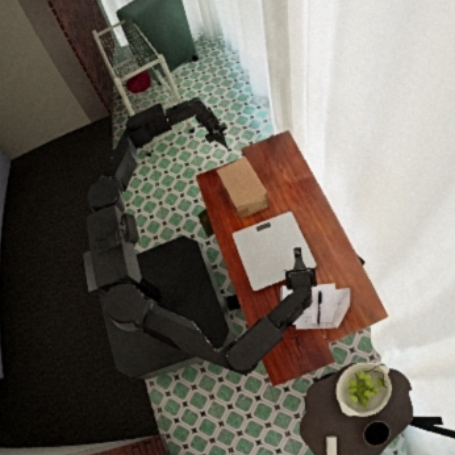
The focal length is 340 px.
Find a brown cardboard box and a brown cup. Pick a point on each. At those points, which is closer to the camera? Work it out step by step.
Brown cardboard box: at (241, 179), depth ≈ 139.5 cm
Brown cup: at (374, 437), depth ≈ 83.3 cm
Depths: 83.3 < 139.5
Closer: brown cup
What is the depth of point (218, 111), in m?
2.44
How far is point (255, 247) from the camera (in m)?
1.35
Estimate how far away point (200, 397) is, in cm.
151.5
